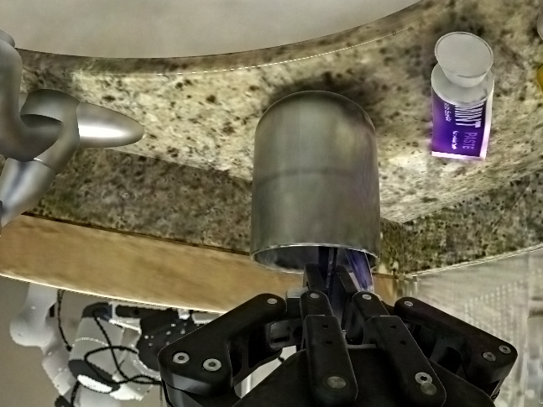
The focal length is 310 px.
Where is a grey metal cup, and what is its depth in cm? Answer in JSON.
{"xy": [312, 153], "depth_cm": 15.8}
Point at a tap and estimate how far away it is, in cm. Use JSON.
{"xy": [55, 121], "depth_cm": 17.3}
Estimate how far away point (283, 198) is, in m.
0.158
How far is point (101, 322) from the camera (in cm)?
24.3
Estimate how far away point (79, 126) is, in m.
0.199
